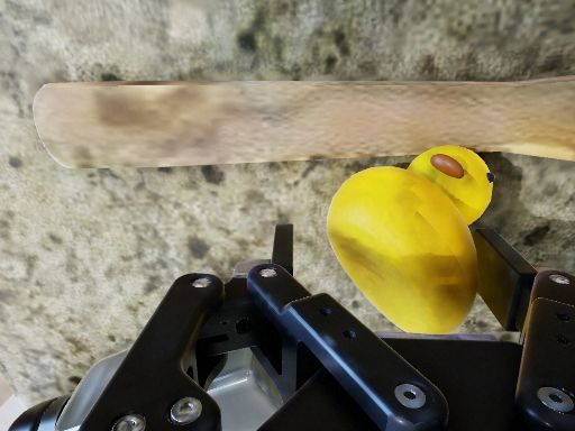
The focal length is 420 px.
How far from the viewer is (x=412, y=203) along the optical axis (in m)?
0.139

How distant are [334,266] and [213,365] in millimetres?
101

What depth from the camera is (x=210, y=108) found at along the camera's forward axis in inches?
6.33

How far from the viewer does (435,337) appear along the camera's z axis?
0.099 m

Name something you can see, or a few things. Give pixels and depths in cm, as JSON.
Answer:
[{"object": "wooden spoon", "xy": [486, 119], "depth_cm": 15.8}]

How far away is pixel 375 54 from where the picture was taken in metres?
0.156

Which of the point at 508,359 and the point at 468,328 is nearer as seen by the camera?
the point at 508,359

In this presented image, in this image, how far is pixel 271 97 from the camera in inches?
6.21

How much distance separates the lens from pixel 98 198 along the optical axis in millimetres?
194

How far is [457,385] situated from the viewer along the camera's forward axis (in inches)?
3.33

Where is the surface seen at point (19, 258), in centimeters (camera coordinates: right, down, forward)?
(-13.7, 2.2, 21.4)

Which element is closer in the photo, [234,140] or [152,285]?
[234,140]

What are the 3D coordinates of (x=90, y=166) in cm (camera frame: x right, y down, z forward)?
(-8.2, -2.0, 17.6)

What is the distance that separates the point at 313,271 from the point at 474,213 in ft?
0.269

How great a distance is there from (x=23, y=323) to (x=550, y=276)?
0.259m

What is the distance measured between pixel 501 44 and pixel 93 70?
0.504 ft

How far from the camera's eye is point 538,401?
7.2 centimetres

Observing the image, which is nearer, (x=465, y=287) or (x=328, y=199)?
(x=465, y=287)
